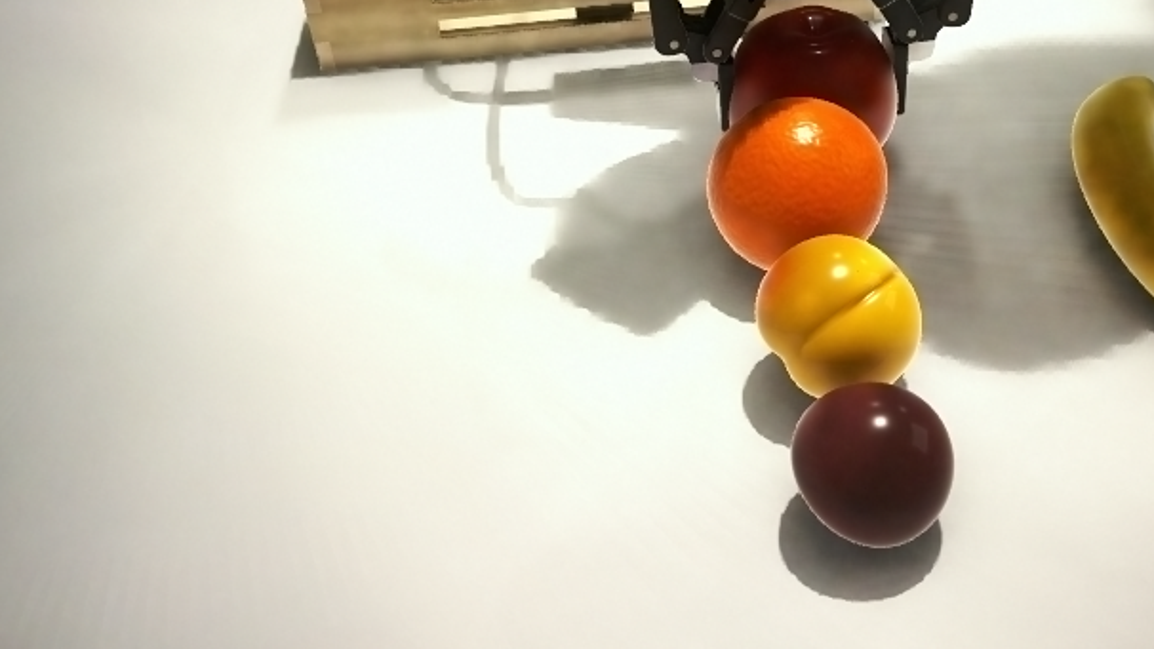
**Question:** How wide is the dark plum at x=852, y=472, for grasping purposes in cm?
**Answer:** 5.3

**Question:** Using depth, how far is the yellow peach at x=835, y=328 from the orange fruit at x=829, y=166 in cm?
**Answer:** 7.7

**Question:** How far is the yellow banana from me, looking through this camera in cm?
**Answer:** 54.3

